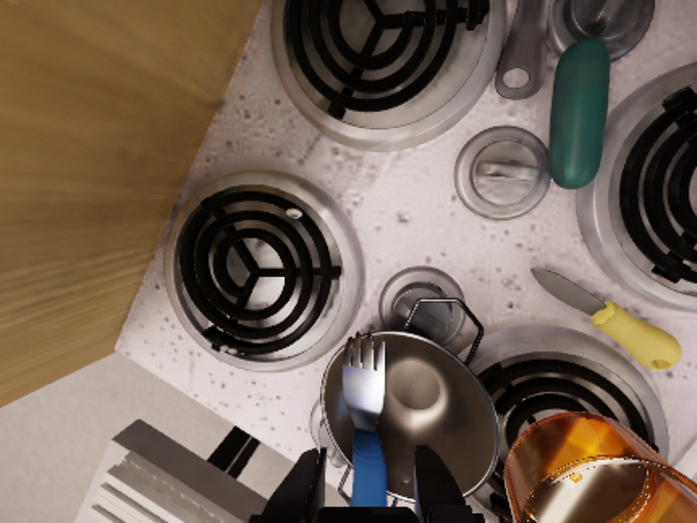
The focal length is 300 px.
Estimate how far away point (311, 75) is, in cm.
16.6
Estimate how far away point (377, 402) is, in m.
0.153
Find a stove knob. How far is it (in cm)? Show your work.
Pixel: (505, 164)
Edge pixels: (503, 139), (503, 205)
Span in pixels = 205 - 139 = 66 px
True span: about 3.6 cm
Distance from the camera = focal length * true span / span in pixels = 300 * 3.6 / 66 = 16.4 cm
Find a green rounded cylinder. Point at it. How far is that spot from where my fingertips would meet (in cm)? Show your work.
Where the fingertips would meet: pixel (370, 464), depth: about 14.4 cm
Green rounded cylinder: pixel (576, 70), depth: about 14.6 cm
Forward = object depth - fingertip depth = 14.6 - 14.4 = 0.2 cm
Right of the fingertips: about 10.1 cm
Down from the fingertips: about -19.1 cm
Total distance = sqrt(forward^2 + right^2 + down^2) = sqrt(0.2^2 + 10.1^2 + (-19.1)^2) = 21.6 cm
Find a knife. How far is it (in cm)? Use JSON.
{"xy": [634, 339], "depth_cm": 15.9}
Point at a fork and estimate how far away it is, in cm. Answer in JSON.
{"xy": [371, 480], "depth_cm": 15.9}
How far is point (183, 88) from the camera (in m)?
0.164
